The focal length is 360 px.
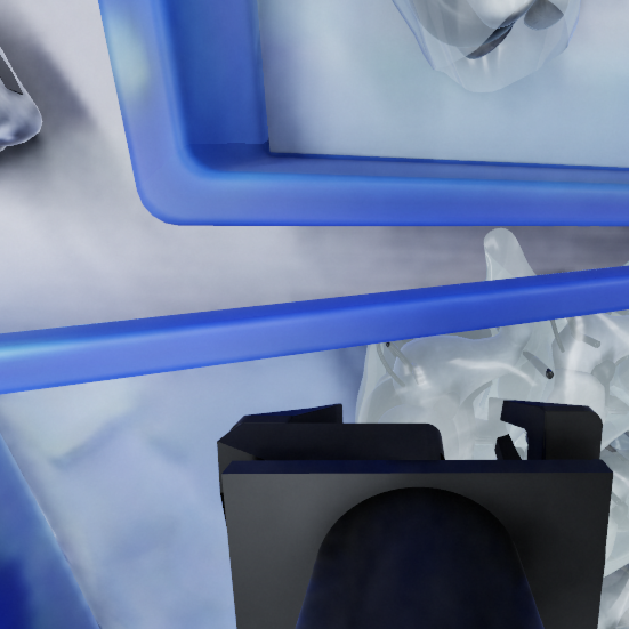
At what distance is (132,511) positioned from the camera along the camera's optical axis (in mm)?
273

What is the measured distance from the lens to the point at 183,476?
0.862ft

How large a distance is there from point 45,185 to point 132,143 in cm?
11.7

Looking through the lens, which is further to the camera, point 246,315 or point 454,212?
point 246,315

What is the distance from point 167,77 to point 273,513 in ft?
0.404

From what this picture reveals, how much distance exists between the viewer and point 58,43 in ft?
0.635

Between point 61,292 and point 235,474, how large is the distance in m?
0.172

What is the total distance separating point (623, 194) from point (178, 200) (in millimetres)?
159

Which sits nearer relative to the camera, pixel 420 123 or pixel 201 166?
pixel 201 166

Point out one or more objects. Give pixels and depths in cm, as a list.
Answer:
- blue tray (198, 89): 12.7 cm

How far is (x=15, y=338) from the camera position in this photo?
153 mm

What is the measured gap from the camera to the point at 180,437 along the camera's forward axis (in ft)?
0.830

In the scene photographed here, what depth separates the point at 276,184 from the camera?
0.122 meters

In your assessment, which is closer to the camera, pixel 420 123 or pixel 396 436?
pixel 396 436

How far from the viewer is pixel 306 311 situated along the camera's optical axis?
13.7cm

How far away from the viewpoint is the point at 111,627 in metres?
0.307

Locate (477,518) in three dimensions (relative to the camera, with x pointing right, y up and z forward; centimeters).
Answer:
(4.2, -5.0, 8.2)

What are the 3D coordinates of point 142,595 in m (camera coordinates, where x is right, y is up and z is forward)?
(-0.101, -0.188, 0.297)
